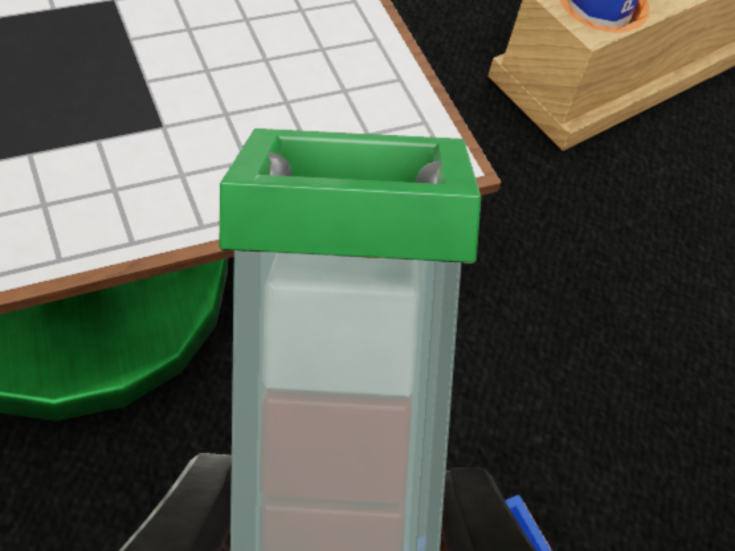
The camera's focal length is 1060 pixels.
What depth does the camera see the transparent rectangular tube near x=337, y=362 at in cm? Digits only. 10.0
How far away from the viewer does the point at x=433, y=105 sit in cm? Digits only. 28.9
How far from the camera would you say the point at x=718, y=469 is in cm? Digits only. 35.0
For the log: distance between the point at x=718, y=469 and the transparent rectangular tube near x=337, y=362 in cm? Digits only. 28.2
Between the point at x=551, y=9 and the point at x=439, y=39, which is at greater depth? point at x=439, y=39
